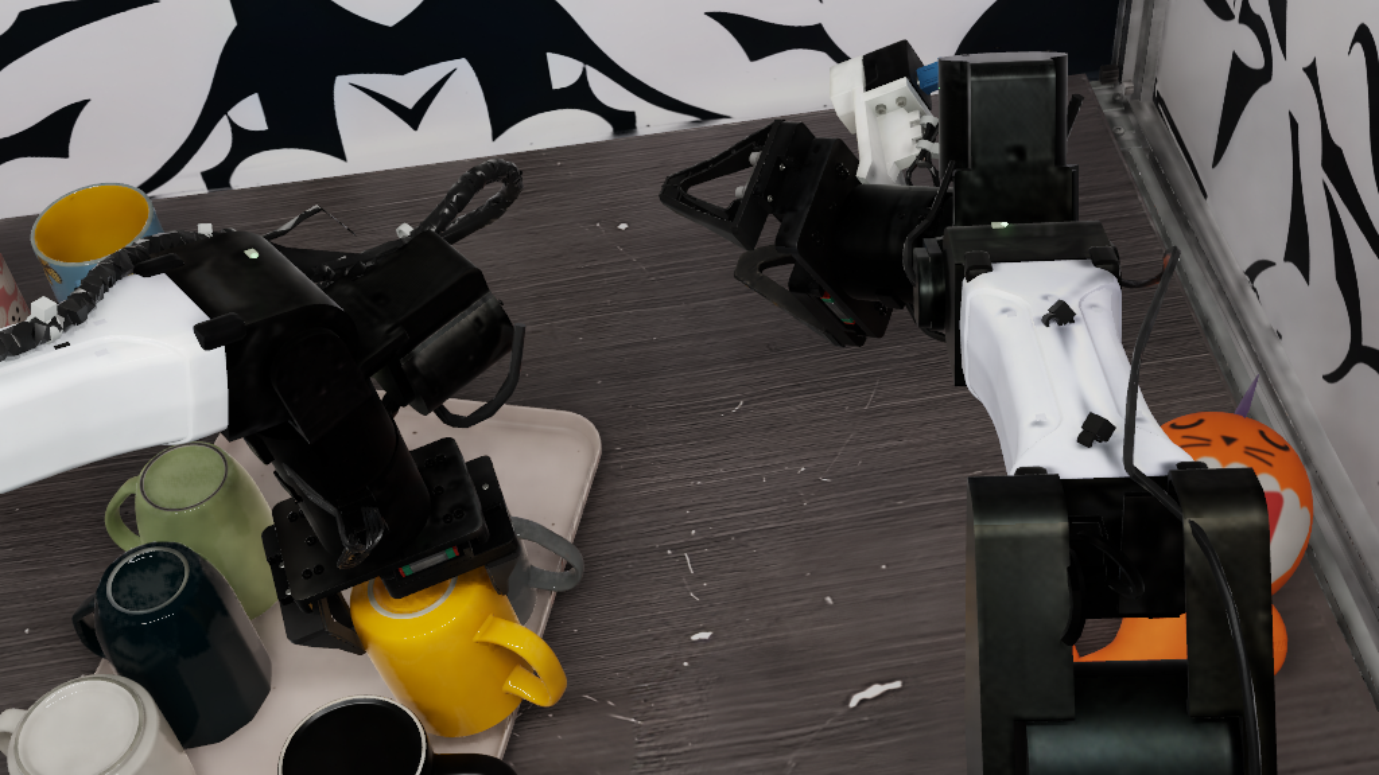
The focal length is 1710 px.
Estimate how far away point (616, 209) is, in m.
1.34
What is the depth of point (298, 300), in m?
0.72
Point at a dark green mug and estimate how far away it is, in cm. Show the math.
Location: (206, 696)
Edge pixels: (110, 565), (255, 715)
Span in pixels = √((255 - 110)² + (715 - 565)²) = 209 px
Physical span ≈ 13.0 cm
Distance = focal length · physical span / span in pixels = 1710 · 13.0 / 209 = 106.4 cm
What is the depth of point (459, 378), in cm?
81.6
